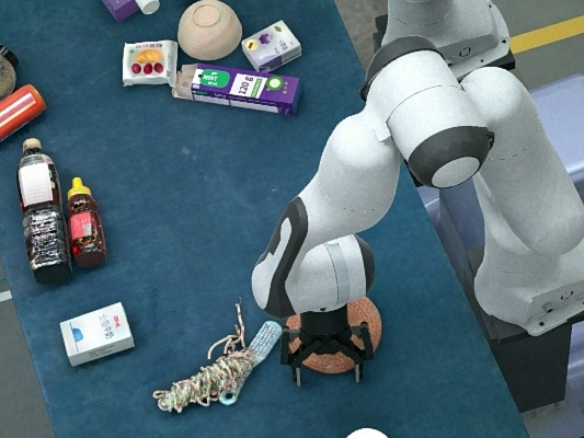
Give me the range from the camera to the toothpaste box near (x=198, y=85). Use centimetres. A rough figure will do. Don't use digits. three hundred twenty-seven centimetres
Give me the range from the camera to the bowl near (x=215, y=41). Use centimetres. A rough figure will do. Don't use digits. three hundred thirty-two centimetres
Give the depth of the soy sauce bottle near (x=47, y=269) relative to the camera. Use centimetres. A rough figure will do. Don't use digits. three hundred ten centimetres
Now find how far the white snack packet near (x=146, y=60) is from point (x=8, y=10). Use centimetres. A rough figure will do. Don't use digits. thirty-one centimetres
